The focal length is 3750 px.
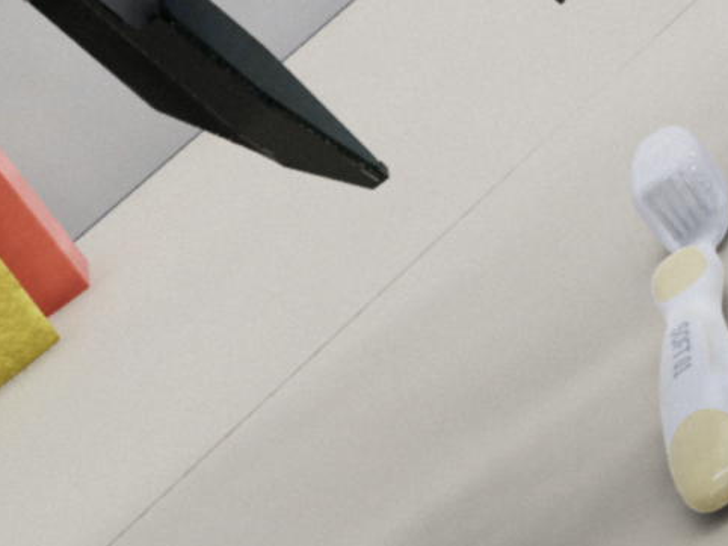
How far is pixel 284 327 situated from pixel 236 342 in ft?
0.091

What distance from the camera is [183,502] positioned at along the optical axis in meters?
0.829

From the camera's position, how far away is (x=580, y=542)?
60.8 centimetres

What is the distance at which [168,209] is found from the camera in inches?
48.61

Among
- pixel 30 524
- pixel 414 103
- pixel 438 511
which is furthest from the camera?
pixel 414 103

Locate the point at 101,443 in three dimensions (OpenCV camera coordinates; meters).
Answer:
(-0.066, 0.043, 0.953)

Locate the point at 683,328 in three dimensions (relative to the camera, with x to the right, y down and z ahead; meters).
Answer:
(0.054, 0.009, 0.630)

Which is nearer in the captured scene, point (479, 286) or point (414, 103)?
point (479, 286)

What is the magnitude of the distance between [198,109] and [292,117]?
16 millimetres

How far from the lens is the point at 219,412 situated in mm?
890

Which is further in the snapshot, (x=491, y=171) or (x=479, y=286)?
(x=491, y=171)

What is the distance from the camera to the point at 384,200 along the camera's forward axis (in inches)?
39.00

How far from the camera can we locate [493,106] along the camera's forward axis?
1.006 metres

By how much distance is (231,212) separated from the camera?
3.746ft

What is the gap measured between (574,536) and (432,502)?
8.0 cm

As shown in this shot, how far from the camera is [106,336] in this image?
1.093 meters

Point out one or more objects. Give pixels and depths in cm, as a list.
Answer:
- white toothbrush (692,409): 59.1 cm

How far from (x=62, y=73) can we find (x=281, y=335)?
421 mm
